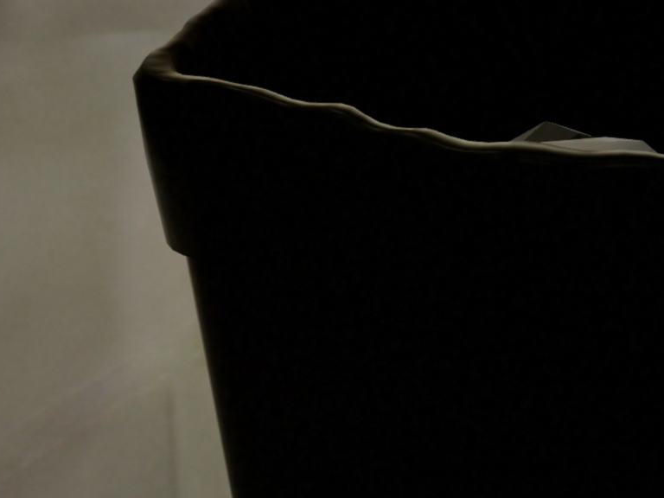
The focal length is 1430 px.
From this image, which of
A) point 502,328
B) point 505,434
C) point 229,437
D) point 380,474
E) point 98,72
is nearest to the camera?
point 502,328

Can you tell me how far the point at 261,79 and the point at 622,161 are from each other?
204mm

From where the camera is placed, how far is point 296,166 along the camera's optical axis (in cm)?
47.7

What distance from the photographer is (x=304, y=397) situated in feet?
1.770

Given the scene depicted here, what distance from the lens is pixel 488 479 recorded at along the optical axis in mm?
505

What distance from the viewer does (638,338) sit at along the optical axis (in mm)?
449

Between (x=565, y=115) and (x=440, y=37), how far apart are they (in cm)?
7.4

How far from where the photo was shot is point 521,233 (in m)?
0.438

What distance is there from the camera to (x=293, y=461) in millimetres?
562

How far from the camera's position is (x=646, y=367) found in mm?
462

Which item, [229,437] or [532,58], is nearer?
[229,437]

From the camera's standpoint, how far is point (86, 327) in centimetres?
96.0

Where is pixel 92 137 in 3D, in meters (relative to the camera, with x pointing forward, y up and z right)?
(1.231, 0.096, -0.207)

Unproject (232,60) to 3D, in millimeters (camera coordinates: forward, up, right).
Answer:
(557, 73, -39)

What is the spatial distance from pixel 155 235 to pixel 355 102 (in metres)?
0.444

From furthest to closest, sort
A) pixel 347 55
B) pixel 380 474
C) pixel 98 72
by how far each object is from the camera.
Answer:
pixel 98 72
pixel 347 55
pixel 380 474

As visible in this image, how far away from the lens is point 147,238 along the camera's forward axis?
3.503ft

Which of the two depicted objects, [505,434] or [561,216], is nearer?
[561,216]

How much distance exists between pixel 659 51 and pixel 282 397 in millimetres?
266

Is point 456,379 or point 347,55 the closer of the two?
point 456,379

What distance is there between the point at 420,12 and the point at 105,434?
330 mm

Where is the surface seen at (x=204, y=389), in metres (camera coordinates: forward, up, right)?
(0.891, -0.087, -0.079)
